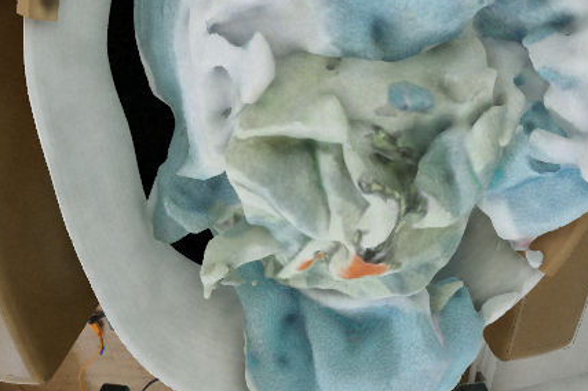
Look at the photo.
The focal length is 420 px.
Prompt: what's the in-plane offset to the pale green cloth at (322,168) from the tool tip's line
Response: Aligning the claw with the pale green cloth in the gripper's frame takes 0.014 metres right and 0.035 metres up.

Prompt: How far laterally do the gripper fingers have to travel to be aligned with point (585,266)?
Response: The lateral offset of point (585,266) from the gripper fingertips is 0.313 metres right.

Prompt: fingertips to the pale green cloth, forward component along the approach axis only?
Response: In the gripper's forward direction, the gap from the tips to the pale green cloth measures 0.117 metres.

Prompt: I need the distance from the fingertips to point (168,313).
Response: Distance from the claw tips to point (168,313) is estimated at 0.229 metres.

Prompt: how much further forward from fingertips to point (585,266)
Response: The forward distance from the fingertips along the gripper's pointing direction to point (585,266) is 0.249 metres.

